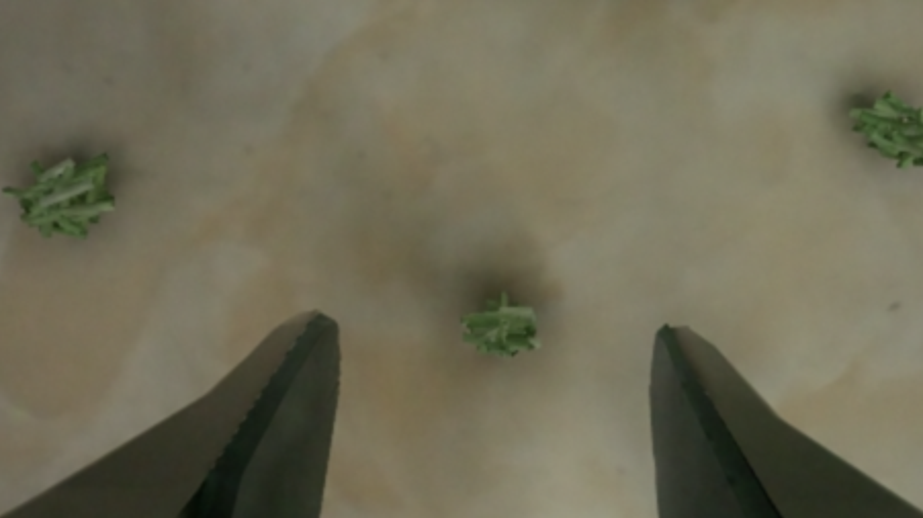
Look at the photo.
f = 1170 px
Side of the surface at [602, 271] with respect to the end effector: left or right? Right for the surface at [602, 271].
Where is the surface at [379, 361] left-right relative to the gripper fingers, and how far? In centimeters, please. Maybe 1.9 centimeters left.
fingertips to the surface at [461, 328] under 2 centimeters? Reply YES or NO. NO.
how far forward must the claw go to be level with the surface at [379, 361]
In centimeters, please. I'd say 1.7 centimeters.
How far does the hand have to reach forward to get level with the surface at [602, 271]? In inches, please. 1.1 inches along the approach axis.
